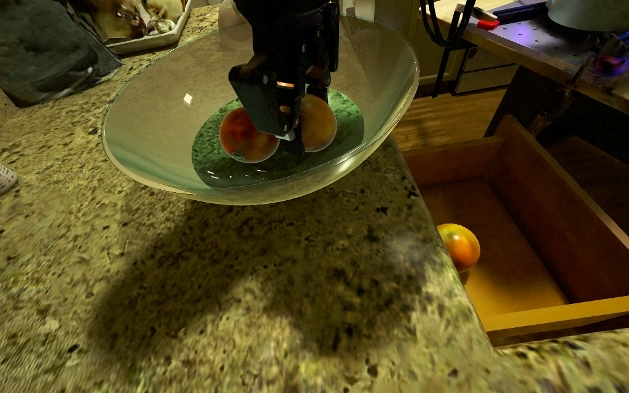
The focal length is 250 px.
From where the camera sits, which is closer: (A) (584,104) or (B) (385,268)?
(B) (385,268)

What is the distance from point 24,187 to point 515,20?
928 mm

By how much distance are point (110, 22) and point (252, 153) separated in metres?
0.560

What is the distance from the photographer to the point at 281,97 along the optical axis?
0.721 ft

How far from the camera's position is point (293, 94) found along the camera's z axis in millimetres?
212

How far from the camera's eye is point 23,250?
27.6 cm

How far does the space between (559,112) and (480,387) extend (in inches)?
20.96

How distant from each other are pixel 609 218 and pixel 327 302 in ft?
1.085

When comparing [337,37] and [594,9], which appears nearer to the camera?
[337,37]

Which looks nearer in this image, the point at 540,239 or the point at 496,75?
the point at 540,239

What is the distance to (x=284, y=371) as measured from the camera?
0.182 meters

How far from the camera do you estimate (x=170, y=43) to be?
57.9cm

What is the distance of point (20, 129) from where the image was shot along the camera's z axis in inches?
17.02

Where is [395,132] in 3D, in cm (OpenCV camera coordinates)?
(52.8, -41.3, 165.1)

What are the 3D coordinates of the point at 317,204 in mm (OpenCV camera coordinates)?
(3, 9, 266)

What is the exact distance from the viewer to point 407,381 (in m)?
0.170

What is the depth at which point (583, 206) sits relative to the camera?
0.299 metres
